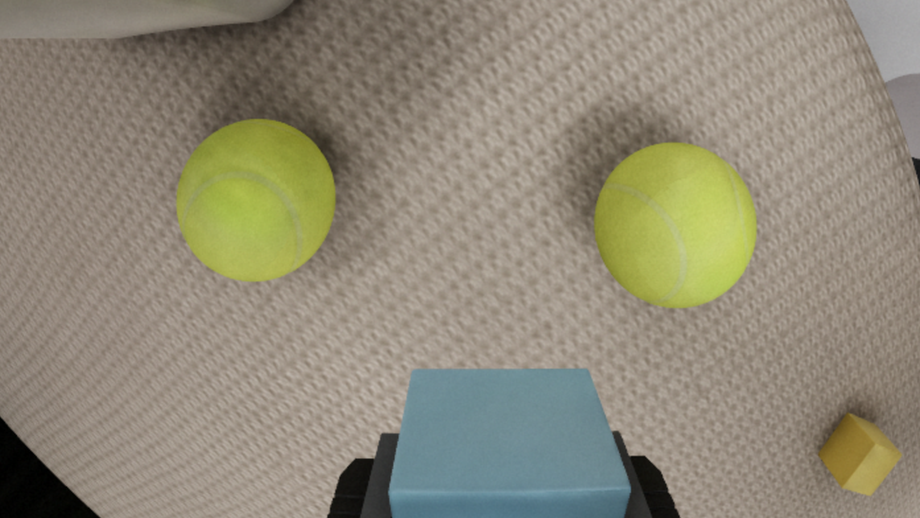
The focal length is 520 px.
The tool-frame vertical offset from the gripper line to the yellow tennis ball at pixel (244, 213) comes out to 0.034 m up.
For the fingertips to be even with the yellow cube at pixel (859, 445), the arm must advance 0.124 m.
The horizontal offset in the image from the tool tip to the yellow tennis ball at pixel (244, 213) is 0.086 m left.
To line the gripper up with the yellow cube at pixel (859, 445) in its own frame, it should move 0.234 m right and 0.107 m down.
